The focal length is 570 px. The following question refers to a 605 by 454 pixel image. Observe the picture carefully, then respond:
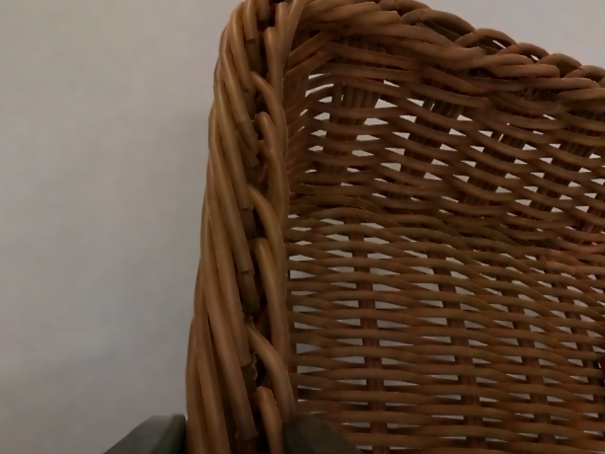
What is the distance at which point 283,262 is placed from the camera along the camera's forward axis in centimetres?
10.0

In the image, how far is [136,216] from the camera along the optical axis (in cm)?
20.3

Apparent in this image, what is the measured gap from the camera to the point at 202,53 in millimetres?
253

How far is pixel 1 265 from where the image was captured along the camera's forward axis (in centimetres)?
17.4

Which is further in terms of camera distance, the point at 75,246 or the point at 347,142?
the point at 75,246

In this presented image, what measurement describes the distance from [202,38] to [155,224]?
0.100m

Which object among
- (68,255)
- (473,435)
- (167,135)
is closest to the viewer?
(473,435)

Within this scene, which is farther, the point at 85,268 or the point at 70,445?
the point at 85,268

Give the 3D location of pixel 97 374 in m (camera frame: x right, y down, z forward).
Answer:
(-0.064, 0.046, 0.173)

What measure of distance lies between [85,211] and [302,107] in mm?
92

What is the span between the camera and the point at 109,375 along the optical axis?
174 millimetres

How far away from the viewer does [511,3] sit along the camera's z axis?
0.387 metres

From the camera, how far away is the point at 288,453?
0.078 m

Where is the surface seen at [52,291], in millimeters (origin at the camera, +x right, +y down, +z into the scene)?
(-81, 21, 178)

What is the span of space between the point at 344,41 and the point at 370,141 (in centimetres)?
3.3

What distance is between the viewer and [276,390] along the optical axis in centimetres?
8.9

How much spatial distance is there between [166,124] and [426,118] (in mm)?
109
